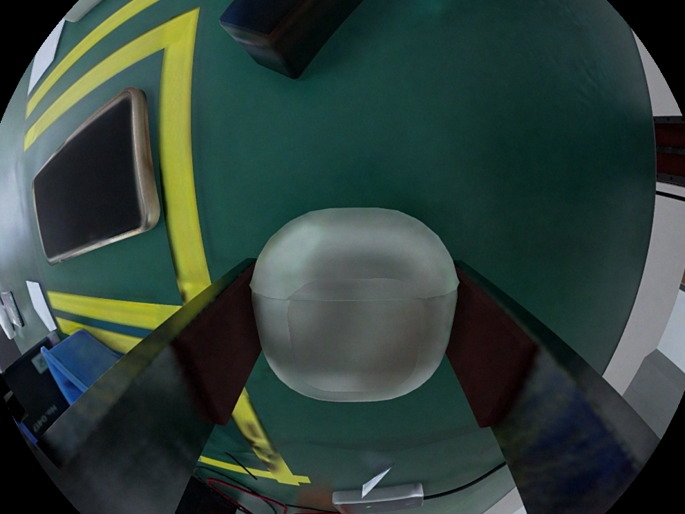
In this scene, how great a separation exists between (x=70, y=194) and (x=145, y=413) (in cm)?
18.6

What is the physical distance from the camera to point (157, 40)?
0.08 metres

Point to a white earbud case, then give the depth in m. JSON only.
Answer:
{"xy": [358, 297], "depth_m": 0.051}

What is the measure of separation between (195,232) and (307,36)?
103mm

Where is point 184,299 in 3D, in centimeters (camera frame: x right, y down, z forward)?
(-9.2, 2.5, 12.6)

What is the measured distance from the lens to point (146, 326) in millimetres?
135

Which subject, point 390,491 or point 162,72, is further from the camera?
point 390,491

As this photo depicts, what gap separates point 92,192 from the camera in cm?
9.6

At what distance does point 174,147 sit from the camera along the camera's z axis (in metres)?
0.10

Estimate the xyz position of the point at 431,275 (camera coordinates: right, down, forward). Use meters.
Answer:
(0.019, 0.004, 0.050)

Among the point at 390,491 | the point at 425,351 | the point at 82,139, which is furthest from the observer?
the point at 390,491

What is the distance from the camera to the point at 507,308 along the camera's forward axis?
42 mm

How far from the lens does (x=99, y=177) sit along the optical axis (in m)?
0.09

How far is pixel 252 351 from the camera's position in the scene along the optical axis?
0.06 m

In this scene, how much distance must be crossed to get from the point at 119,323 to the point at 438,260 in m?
0.22

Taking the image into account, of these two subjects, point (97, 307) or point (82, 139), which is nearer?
point (82, 139)

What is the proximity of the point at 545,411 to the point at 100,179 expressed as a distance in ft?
0.65

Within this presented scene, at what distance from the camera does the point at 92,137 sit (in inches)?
3.37

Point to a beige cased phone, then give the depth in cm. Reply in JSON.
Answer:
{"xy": [97, 168], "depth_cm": 9.2}
